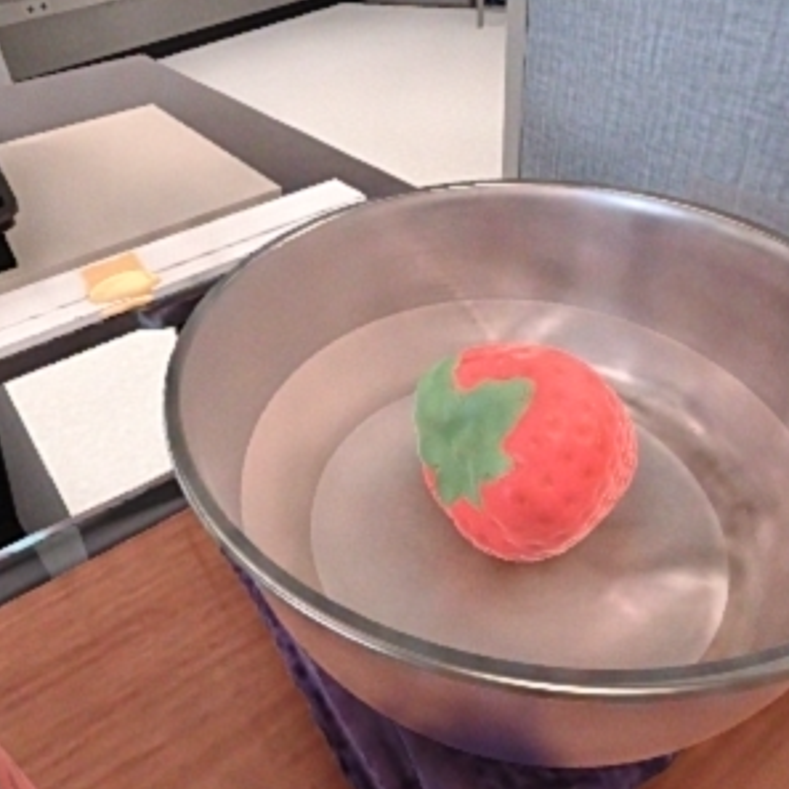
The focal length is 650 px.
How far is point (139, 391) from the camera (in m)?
1.34
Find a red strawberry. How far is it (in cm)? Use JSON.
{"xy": [484, 429], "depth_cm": 11.5}
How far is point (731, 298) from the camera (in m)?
0.13
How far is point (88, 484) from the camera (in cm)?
114.5
